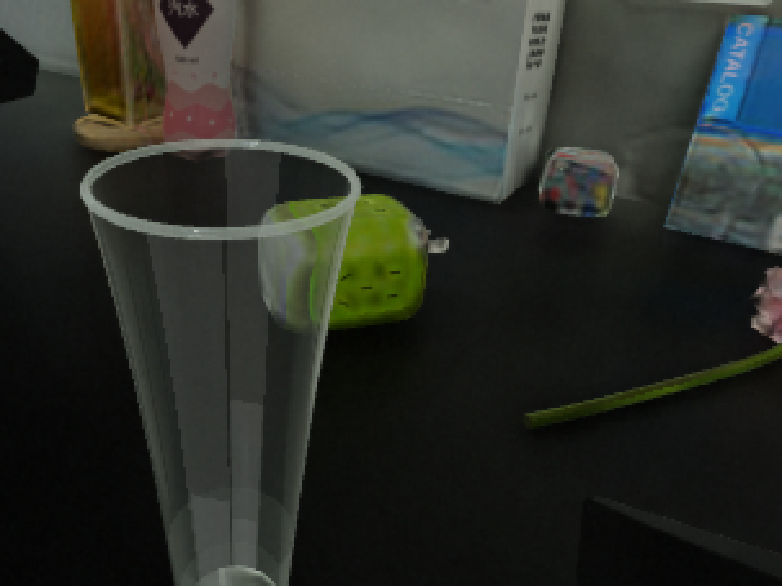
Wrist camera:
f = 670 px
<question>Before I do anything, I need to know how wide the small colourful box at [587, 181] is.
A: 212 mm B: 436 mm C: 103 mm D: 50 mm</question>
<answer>D</answer>
